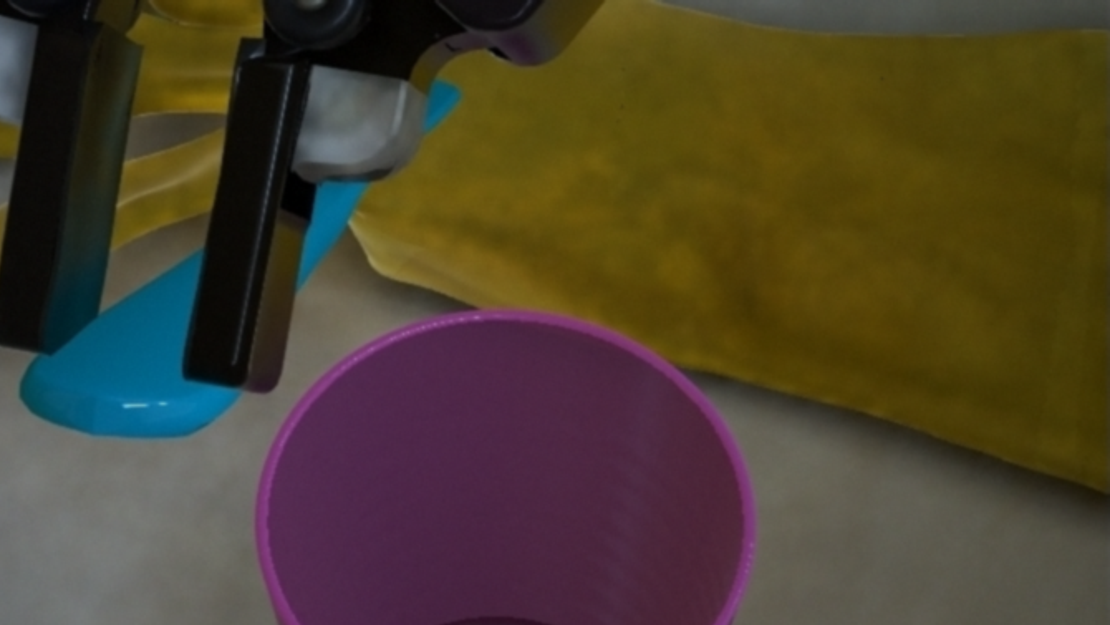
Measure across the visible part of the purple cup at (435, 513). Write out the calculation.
Real size ≈ 7.8 cm
Edges: (255, 513), (755, 513)
Size in pixels = 755 - 255 = 500 px
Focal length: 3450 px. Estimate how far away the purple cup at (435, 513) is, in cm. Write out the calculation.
Distance from the camera = focal length · real size / size in pixels = 3450 · 7.8 / 500 = 53.8 cm
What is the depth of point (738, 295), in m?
0.649
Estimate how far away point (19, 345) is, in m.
0.391
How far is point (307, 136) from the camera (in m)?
0.389
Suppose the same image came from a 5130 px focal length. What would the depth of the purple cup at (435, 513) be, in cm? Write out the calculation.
Distance from the camera = focal length · real size / size in pixels = 5130 · 7.8 / 500 = 80.0 cm
